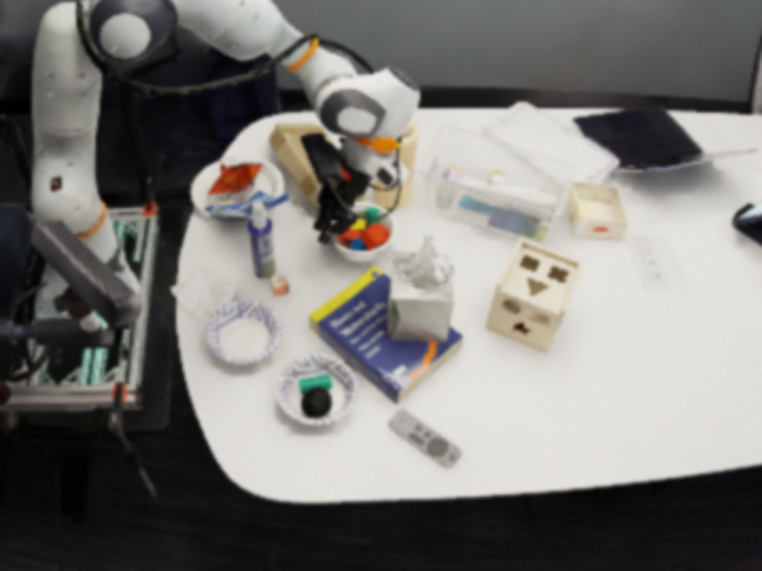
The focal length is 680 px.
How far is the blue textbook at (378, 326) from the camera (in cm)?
135.4
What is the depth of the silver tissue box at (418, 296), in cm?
120.9
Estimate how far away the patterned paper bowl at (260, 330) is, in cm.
133.3
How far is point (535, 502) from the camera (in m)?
1.885
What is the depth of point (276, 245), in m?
1.471
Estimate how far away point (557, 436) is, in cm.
121.5
